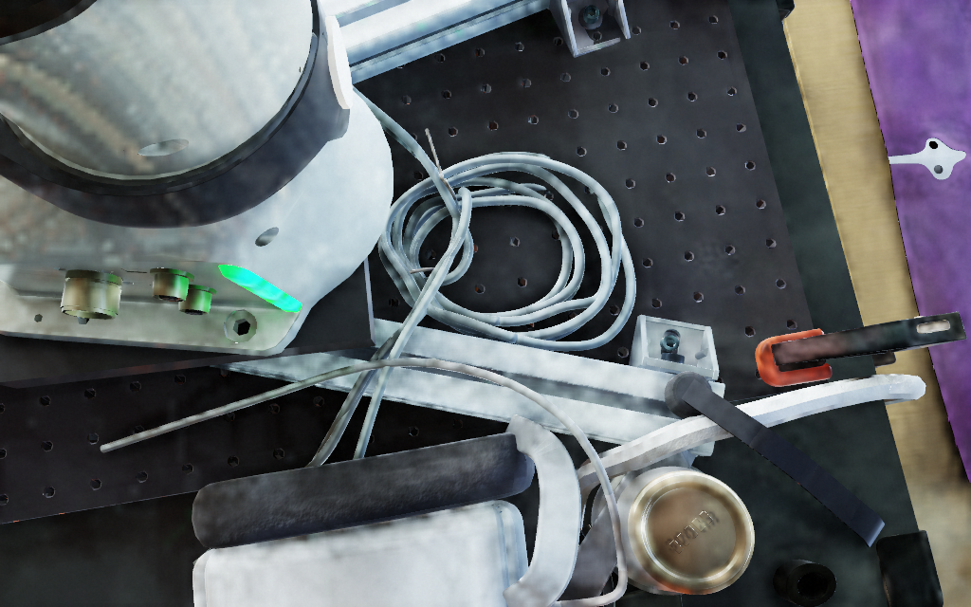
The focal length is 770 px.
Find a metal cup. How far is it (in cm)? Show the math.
Position in the image: (681, 513)
Opposite edges: (621, 539), (751, 521)
Size in the image = √((751 − 621)² + (539 − 521)²) = 131 px
True size ≈ 6.2 cm
Distance from the camera = focal length × true size ÷ size in the image = 770 × 6.2 ÷ 131 = 36.4 cm
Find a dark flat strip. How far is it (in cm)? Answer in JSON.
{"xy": [696, 392], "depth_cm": 38.8}
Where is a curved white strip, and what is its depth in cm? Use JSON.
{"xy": [778, 405], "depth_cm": 39.6}
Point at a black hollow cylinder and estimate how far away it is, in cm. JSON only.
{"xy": [819, 572], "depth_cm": 41.5}
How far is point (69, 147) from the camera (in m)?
0.237
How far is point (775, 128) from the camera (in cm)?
49.2
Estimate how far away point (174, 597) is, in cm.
42.5
